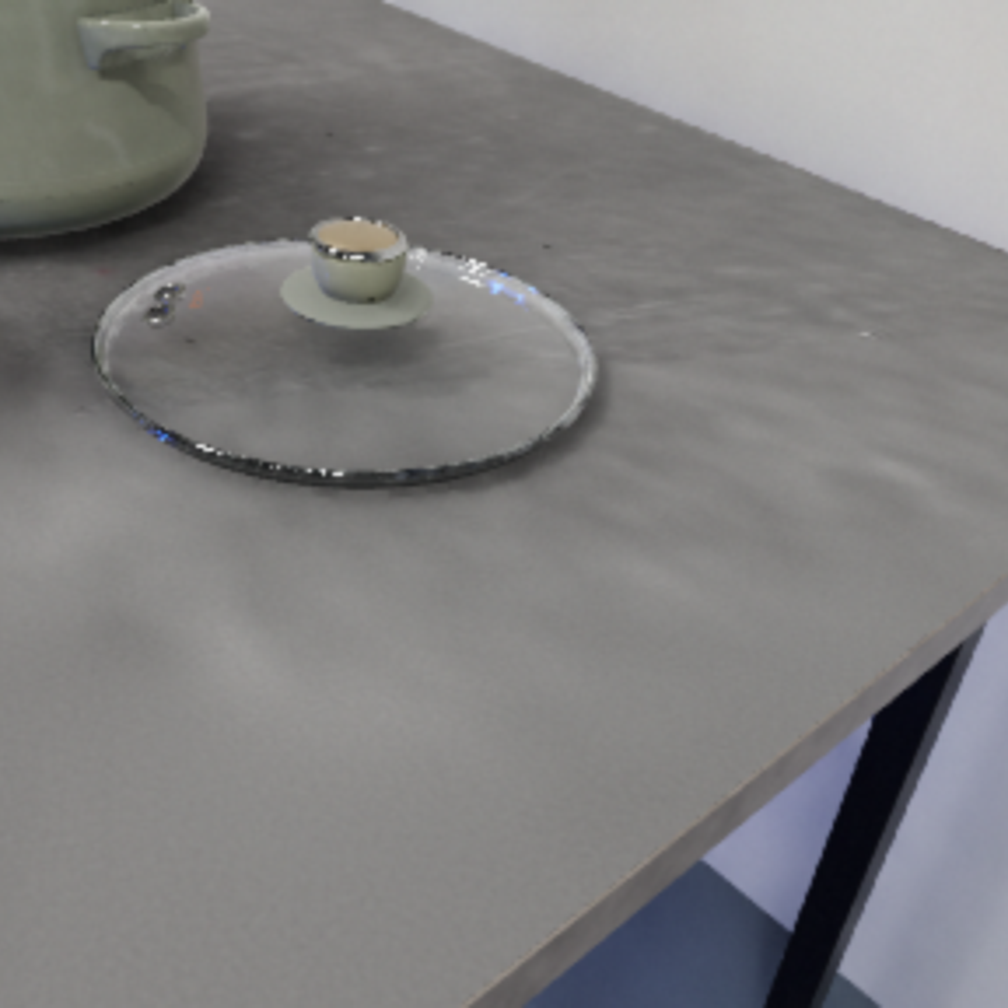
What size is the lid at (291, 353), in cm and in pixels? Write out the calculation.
Real span ≈ 23.4 cm
Endpoints: (91, 353), (595, 353)
Span in the image = 595 - 91 = 504 px
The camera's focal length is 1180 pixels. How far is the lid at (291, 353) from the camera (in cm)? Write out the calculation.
Depth = focal length × real span / span in the image = 1180 × 23.4 / 504 = 54.8 cm
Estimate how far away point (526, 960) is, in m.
0.322
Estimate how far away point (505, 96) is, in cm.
97.4
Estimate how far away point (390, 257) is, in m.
0.536
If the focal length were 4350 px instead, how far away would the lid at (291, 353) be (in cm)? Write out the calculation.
Depth = focal length × real span / span in the image = 4350 × 23.4 / 504 = 202.0 cm
